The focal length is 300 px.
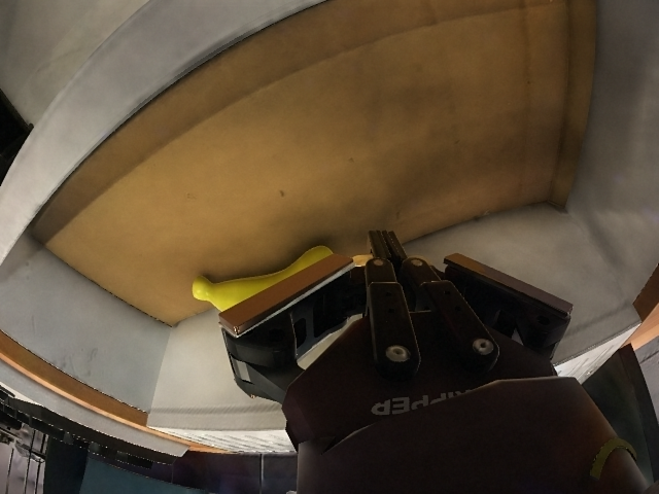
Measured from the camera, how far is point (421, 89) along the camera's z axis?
4.21 inches

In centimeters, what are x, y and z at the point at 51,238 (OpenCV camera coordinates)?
(-17.8, -0.6, 13.8)

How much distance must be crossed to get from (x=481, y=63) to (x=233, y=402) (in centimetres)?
22.0

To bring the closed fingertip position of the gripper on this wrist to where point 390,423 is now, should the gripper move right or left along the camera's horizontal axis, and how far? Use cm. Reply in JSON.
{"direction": "left", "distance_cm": 1.9}

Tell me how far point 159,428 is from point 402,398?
0.204 metres

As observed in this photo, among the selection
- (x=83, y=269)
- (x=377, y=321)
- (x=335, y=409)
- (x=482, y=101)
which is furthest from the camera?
(x=83, y=269)

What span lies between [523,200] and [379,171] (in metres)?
0.104

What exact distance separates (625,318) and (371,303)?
137 mm

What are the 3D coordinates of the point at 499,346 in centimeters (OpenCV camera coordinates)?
(5.3, 3.1, 8.1)

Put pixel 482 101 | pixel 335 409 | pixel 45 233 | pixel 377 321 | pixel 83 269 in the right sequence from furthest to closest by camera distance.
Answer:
pixel 83 269
pixel 45 233
pixel 482 101
pixel 377 321
pixel 335 409

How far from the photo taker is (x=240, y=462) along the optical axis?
9.61 inches

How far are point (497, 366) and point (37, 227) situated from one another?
0.244 m

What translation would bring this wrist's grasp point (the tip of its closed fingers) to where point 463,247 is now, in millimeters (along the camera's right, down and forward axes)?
(54, 2, 2)

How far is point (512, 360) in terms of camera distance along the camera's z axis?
2.96 inches

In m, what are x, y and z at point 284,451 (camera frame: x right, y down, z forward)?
(-0.039, 0.180, 0.224)

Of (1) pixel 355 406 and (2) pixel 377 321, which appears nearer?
(1) pixel 355 406

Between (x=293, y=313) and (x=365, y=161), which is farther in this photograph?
(x=365, y=161)

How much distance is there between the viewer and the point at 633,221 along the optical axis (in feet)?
0.292

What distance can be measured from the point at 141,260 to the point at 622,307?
0.927ft

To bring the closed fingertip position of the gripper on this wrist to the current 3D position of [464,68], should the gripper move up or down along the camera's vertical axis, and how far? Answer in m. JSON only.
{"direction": "up", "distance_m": 0.070}

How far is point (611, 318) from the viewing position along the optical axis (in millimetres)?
103

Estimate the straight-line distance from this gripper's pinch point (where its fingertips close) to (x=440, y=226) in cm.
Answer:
4.8

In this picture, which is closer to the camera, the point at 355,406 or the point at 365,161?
the point at 355,406

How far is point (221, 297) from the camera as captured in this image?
0.592 ft

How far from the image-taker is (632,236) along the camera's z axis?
0.092 metres

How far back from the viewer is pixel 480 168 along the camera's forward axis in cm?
14.6

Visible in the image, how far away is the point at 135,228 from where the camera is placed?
0.149 metres
